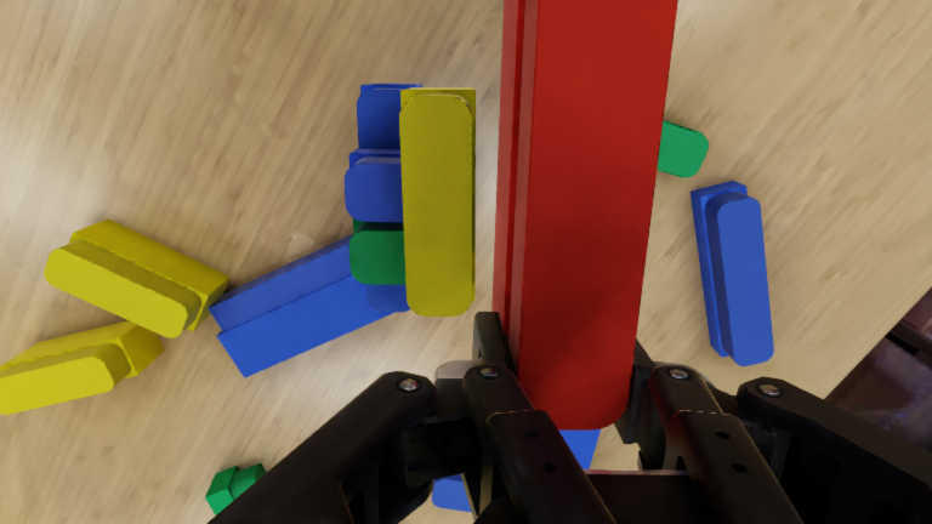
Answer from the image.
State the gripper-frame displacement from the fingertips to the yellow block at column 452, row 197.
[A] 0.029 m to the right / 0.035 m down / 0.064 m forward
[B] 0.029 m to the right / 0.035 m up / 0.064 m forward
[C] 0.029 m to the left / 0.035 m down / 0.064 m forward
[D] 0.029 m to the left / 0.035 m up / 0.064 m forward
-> D
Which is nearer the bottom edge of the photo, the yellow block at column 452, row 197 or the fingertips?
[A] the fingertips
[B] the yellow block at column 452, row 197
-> A
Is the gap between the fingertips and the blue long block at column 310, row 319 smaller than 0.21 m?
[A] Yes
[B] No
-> B
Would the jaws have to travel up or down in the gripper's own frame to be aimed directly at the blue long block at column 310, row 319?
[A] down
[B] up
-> A
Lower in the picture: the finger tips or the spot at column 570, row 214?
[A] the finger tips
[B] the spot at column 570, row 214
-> A
